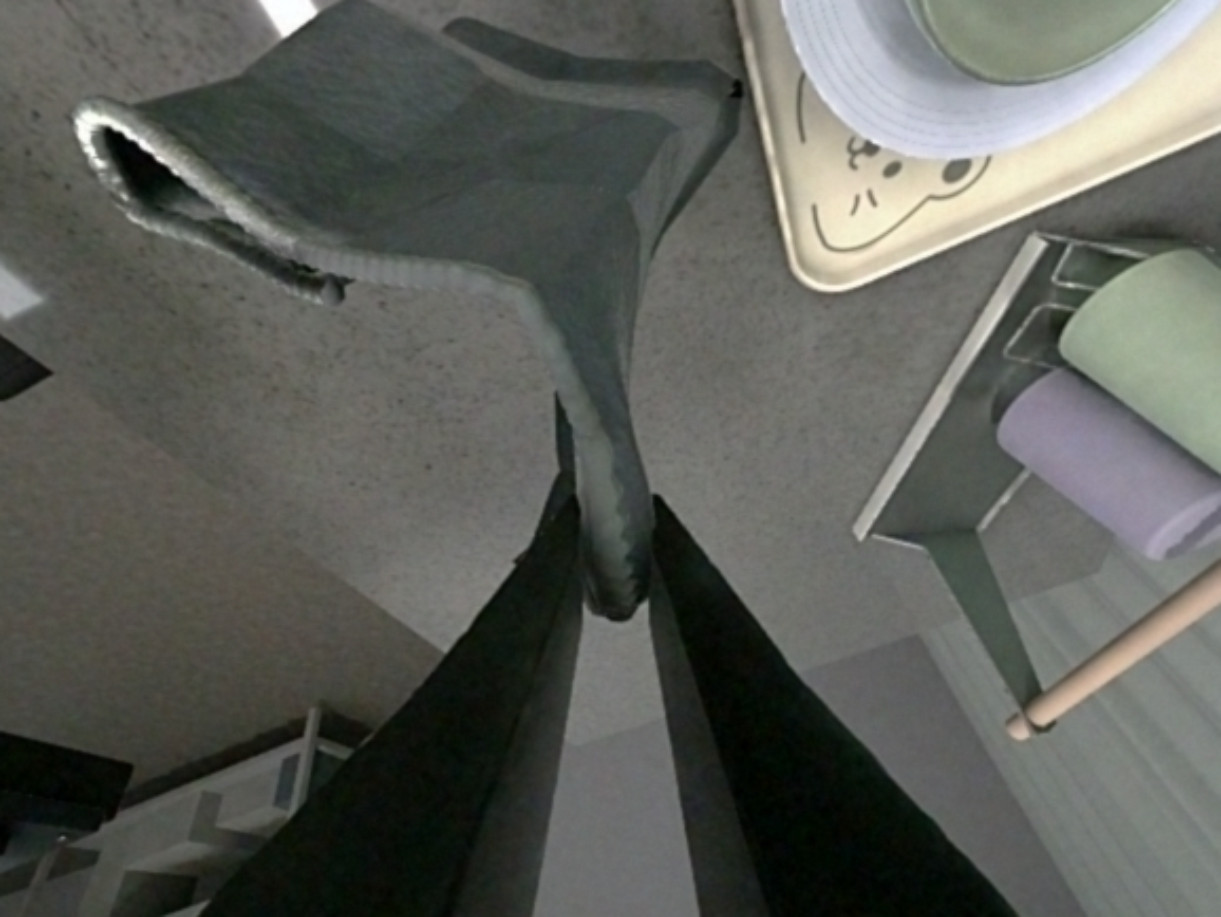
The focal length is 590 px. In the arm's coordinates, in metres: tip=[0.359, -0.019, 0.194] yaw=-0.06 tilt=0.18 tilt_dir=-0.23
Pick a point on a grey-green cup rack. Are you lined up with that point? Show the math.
Grey-green cup rack: at (1015, 328)
Spot straight below the gripper: (522, 90)
Gap right in the image ≈ 0.315 m
Gap up in the image ≈ -0.157 m
Image right, in the arm's axes = (cos(yaw), sin(yaw)) = (cos(-0.06), sin(-0.06)) = (0.998, -0.060)
Image up, in the arm's axes = (-sin(yaw), cos(yaw)) = (0.060, 0.998)
Move = gap right × image right + gap up × image up = 0.315 × (0.998, -0.060) + (-0.157) × (0.060, 0.998) = (0.305, -0.176) m
Target = tip + move = (0.359, -0.019) + (0.305, -0.176) = (0.664, -0.195) m
Length of the move = √(0.305² + (-0.176)²) = 0.352 m
Lined up (within 0.02 m)? 0.352 ≥ 0.02, so no
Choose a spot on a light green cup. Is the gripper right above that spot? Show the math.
Light green cup: at (1181, 385)
Spot straight below the gripper: (522, 90)
Gap right in the image ≈ 0.327 m
Gap up in the image ≈ -0.131 m
Image right, in the arm's axes = (cos(yaw), sin(yaw)) = (cos(-0.06), sin(-0.06)) = (0.998, -0.060)
Image up, in the arm's axes = (-sin(yaw), cos(yaw)) = (0.060, 0.998)
Move = gap right × image right + gap up × image up = 0.327 × (0.998, -0.060) + (-0.131) × (0.060, 0.998) = (0.318, -0.150) m
Target = tip + move = (0.359, -0.019) + (0.318, -0.150) = (0.677, -0.169) m
Length of the move = √(0.318² + (-0.150)²) = 0.352 m
Lined up (within 0.02 m)? 0.352 ≥ 0.02, so no
